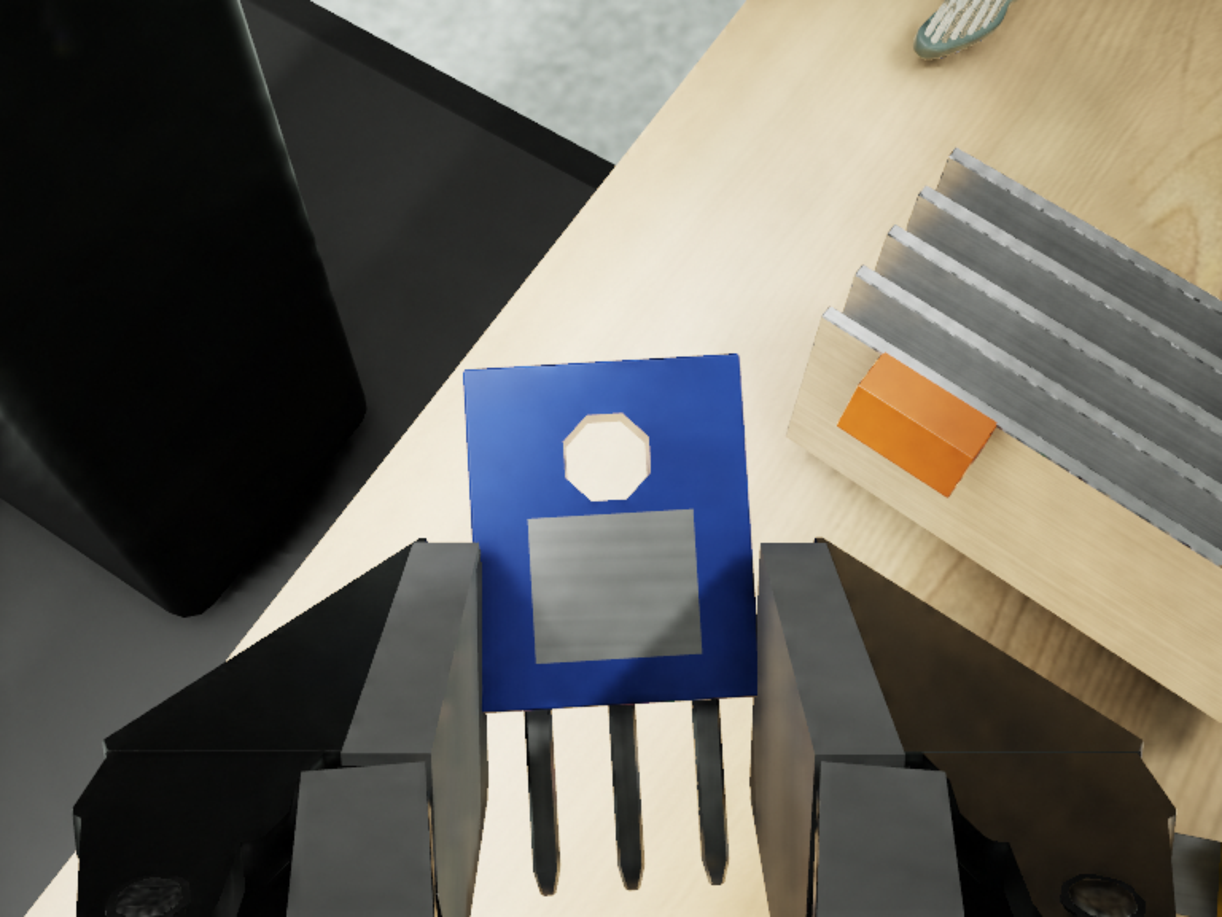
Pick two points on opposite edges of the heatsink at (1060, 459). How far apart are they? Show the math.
Physical span ≈ 6.8 cm
Endpoints: (988, 569), (1180, 277)
Span in pixels = sqrt((1180 - 988)^2 + (569 - 277)^2) = 349 px
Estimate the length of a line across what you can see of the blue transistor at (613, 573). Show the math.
Physical span ≈ 5.0 cm
Endpoints: (600, 361), (634, 889)
Span in pixels = sqrt((634 - 600)^2 + (889 - 361)^2) = 529 px
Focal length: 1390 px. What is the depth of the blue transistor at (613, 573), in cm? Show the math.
Depth = focal length * physical span / span in pixels = 1390 * 5.0 / 529 = 13.1 cm
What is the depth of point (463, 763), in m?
0.113
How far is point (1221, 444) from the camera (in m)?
0.246
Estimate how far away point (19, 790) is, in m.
0.646
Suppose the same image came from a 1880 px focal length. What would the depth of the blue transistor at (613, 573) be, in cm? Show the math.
Depth = focal length * physical span / span in pixels = 1880 * 5.0 / 529 = 17.8 cm
